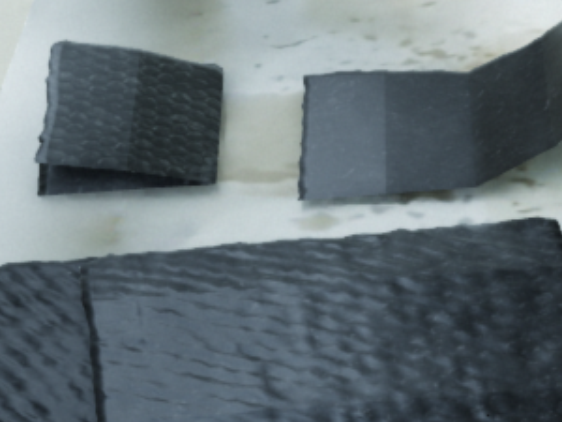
In camera coordinates, pixel [263, 374] has a depth of 1.4 m.
Between the black bubble wrap sheet at [347, 145] and pixel [437, 407], the distance is 0.3 m.
The black bubble wrap sheet at [347, 145] appears at a camera distance of 1.6 m.
Pixel [8, 319] has a depth from the camera of 1.5 m.
The distance between the camera and pixel [154, 162] comes out to 1.6 m.
The distance of pixel [263, 374] from pixel [403, 182] is about 0.2 m.
